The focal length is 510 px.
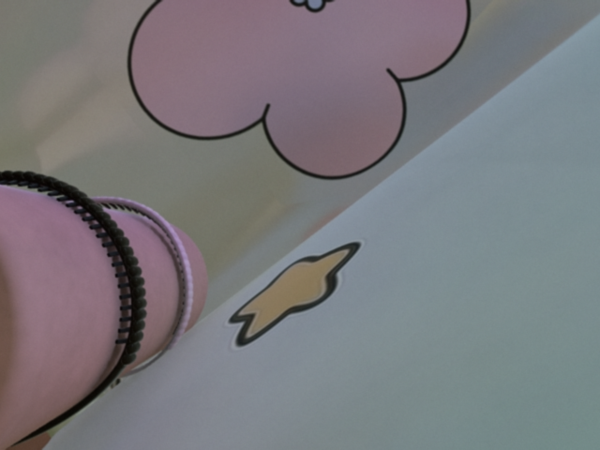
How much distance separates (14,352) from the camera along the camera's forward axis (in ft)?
0.530

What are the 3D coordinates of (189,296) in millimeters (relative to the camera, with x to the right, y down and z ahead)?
(-78, 50, 349)

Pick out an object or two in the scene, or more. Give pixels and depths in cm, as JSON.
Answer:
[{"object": "light pink headband", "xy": [183, 323], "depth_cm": 34.8}, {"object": "black headband", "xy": [125, 357], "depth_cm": 24.0}]

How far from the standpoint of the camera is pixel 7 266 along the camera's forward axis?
16.4 cm

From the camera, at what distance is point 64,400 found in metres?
0.211

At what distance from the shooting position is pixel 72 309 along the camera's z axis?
0.195 meters

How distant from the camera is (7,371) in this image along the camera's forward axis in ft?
0.529

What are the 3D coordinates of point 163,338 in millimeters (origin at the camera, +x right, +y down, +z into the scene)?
(-95, 78, 343)

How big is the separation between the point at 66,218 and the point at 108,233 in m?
0.024

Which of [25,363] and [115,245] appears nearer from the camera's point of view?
[25,363]

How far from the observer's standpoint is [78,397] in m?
0.232

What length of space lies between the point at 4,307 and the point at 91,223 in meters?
0.093

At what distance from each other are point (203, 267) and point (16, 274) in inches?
10.82

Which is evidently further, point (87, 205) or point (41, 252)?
point (87, 205)

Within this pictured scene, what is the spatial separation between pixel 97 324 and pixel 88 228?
0.166 ft

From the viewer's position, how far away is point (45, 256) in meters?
0.185

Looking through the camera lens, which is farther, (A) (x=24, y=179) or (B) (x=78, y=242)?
(A) (x=24, y=179)

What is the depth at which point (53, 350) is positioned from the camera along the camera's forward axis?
0.181 m
